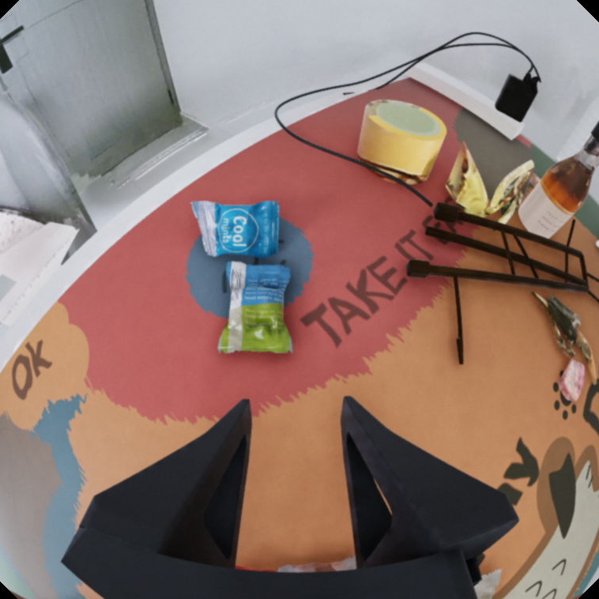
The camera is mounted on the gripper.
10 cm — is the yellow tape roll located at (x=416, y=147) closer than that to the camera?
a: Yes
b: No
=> b: No
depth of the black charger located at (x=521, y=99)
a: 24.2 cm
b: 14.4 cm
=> a: 24.2 cm
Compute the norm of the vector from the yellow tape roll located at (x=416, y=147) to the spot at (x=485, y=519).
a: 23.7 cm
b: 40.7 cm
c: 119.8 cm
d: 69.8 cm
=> a: 23.7 cm
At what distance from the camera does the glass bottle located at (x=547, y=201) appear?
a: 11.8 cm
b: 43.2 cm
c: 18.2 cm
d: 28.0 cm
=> c: 18.2 cm
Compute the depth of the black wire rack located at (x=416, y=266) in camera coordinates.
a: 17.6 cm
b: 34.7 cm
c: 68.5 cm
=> a: 17.6 cm
